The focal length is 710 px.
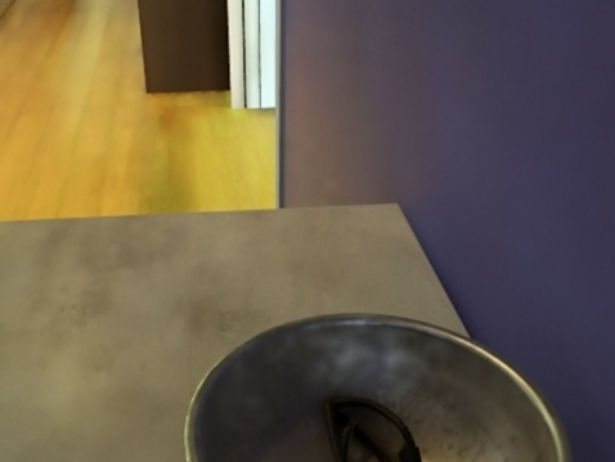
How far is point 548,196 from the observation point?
44.9 cm

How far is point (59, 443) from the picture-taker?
1.465 ft

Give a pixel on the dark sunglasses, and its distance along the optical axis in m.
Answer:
[386, 431], 0.431 m

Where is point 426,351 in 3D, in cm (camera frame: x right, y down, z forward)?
(7.5, 7.8, 44.7)

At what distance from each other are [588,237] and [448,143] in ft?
0.734

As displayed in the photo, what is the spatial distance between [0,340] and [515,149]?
0.408 metres

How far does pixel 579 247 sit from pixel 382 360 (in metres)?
0.137

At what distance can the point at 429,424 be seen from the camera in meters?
0.444

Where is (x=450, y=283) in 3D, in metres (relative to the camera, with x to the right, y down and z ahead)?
(0.124, 0.048, 0.621)

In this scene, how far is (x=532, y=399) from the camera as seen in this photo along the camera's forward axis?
1.285 feet

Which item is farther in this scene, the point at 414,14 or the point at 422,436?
the point at 414,14

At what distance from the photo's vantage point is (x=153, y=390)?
1.622 ft

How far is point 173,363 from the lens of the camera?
1.711 ft

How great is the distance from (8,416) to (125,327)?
0.120 meters

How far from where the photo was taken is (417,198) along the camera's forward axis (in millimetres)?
700

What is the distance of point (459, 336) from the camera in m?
0.436
